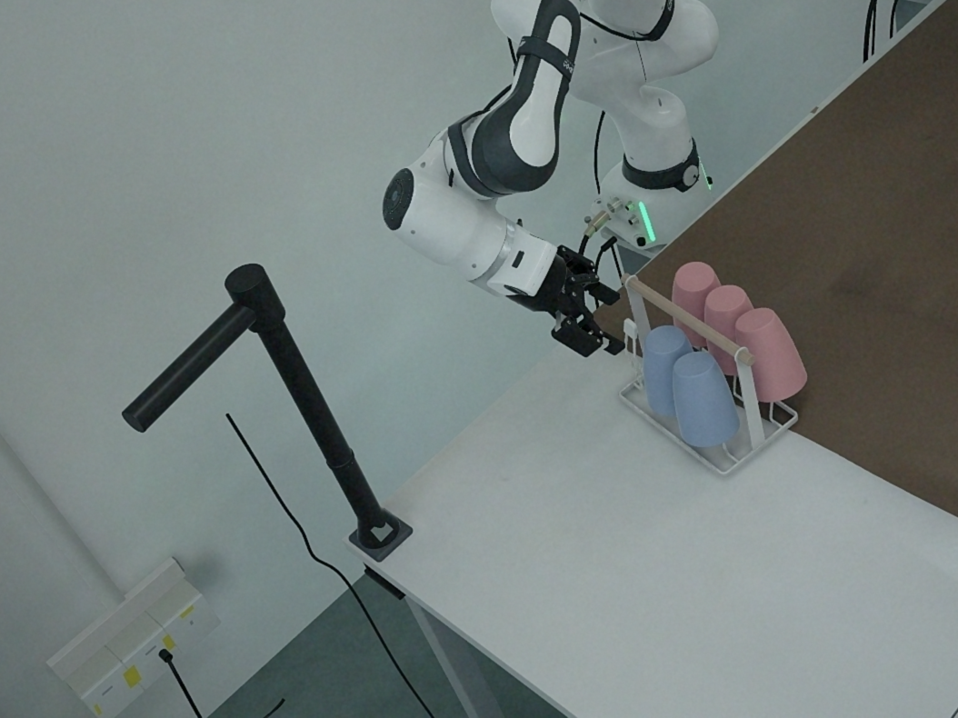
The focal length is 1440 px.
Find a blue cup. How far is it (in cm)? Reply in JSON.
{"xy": [693, 373], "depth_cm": 178.4}
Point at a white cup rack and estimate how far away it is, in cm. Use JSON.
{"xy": [638, 314], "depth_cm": 195.1}
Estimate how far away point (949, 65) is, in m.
2.376
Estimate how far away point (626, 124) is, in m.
2.242
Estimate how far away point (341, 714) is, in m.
2.667
